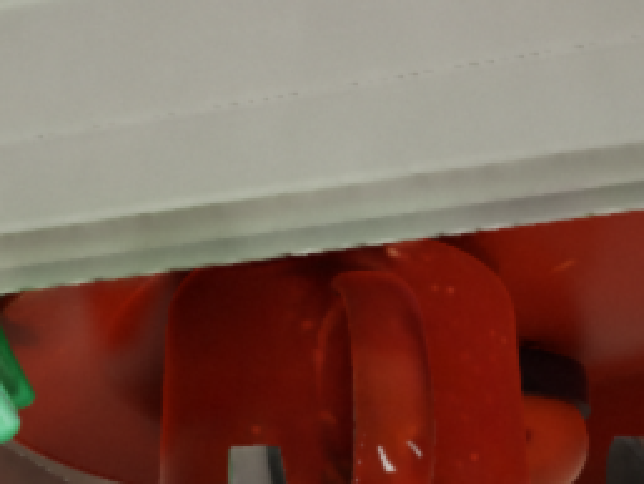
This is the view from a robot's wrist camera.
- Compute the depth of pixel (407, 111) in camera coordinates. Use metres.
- 0.180 meters
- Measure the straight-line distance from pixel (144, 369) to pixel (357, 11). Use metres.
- 0.163 meters
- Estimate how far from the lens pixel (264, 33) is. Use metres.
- 0.190 meters
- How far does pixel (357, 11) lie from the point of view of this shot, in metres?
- 0.188 meters
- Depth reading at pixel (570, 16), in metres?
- 0.181 meters
